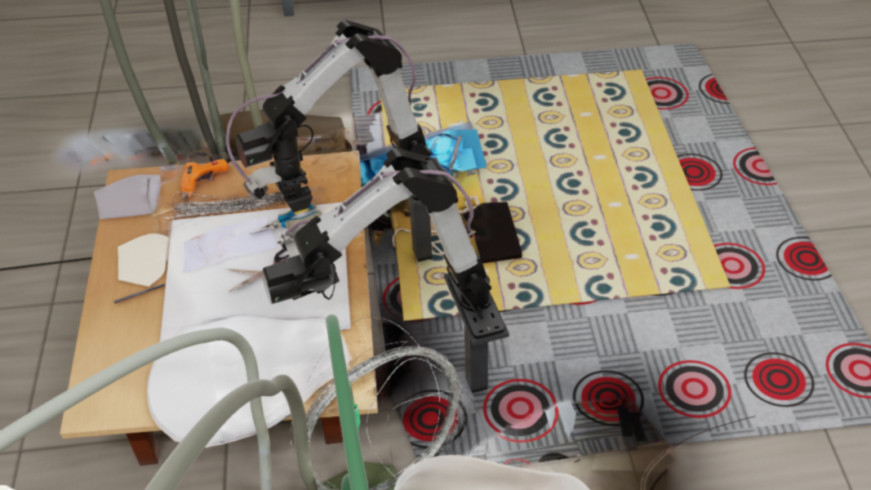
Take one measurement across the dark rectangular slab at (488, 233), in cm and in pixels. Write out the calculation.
True size ≈ 11.6 cm
Endpoints: (474, 238), (514, 226)
Size in pixels = √((514 − 474)² + (238 − 226)²) = 42 px
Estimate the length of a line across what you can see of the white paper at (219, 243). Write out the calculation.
True size ≈ 20.3 cm
Endpoints: (182, 254), (271, 230)
Size in pixels = √((271 − 182)² + (254 − 230)²) = 92 px
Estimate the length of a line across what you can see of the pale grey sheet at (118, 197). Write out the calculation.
True size ≈ 14.5 cm
Endpoints: (96, 200), (159, 192)
Size in pixels = √((159 − 96)² + (200 − 192)²) = 64 px
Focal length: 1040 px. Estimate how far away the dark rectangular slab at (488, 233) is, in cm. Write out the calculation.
Depth = focal length × true size ÷ size in pixels = 1040 × 11.6 ÷ 42 = 287.2 cm
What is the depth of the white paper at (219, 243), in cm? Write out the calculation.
Depth = focal length × true size ÷ size in pixels = 1040 × 20.3 ÷ 92 = 229.5 cm
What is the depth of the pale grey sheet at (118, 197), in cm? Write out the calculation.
Depth = focal length × true size ÷ size in pixels = 1040 × 14.5 ÷ 64 = 235.6 cm
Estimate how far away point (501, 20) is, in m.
3.575
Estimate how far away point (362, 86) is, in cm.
328.6
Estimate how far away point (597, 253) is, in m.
2.768
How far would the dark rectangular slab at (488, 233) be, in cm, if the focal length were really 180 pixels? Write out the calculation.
Depth = focal length × true size ÷ size in pixels = 180 × 11.6 ÷ 42 = 49.7 cm
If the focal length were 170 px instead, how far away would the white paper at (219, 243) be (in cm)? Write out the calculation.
Depth = focal length × true size ÷ size in pixels = 170 × 20.3 ÷ 92 = 37.5 cm
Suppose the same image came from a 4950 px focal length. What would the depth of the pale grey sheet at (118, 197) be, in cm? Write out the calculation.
Depth = focal length × true size ÷ size in pixels = 4950 × 14.5 ÷ 64 = 1121.5 cm
